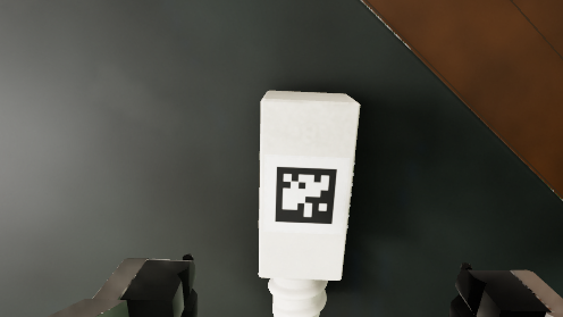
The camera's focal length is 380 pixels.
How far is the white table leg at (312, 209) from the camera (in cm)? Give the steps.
True size ≈ 3.0 cm
Opposite edges: (258, 207), (349, 211)
Apparent size = √((349 - 258)² + (211 - 207)²) = 91 px
Distance = focal length × true size / apparent size = 380 × 3.0 / 91 = 12.5 cm
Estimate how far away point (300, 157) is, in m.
0.119
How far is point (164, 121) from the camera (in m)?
0.145
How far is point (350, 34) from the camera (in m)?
0.134
